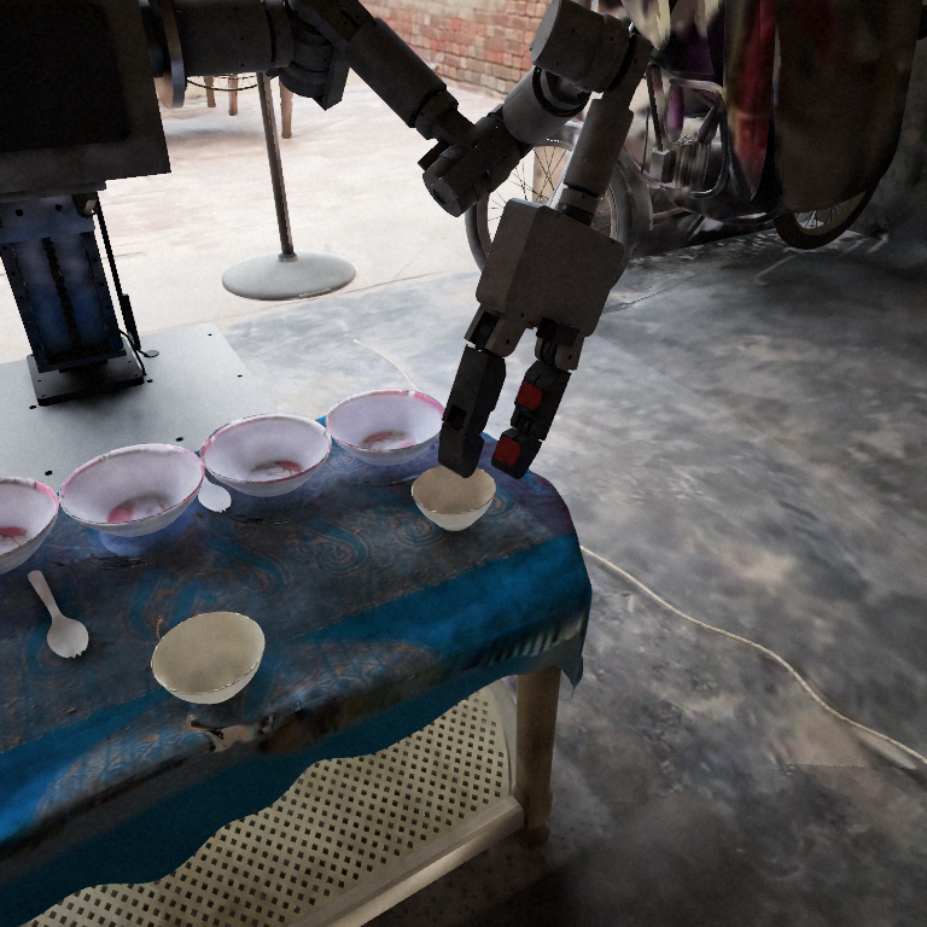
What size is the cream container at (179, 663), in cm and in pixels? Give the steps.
True size ≈ 9.6 cm
Edges: (171, 694), (248, 616)
Size in pixels = sqrt((248 - 171)^2 + (694 - 616)^2) = 110 px
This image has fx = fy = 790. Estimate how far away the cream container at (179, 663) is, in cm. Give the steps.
Distance from the camera = focal length * true size / size in pixels = 790 * 9.6 / 110 = 68.9 cm
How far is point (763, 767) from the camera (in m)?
1.203
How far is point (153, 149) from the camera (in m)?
1.001
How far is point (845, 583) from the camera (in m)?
1.542
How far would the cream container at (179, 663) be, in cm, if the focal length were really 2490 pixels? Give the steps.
Distance from the camera = focal length * true size / size in pixels = 2490 * 9.6 / 110 = 217.3 cm
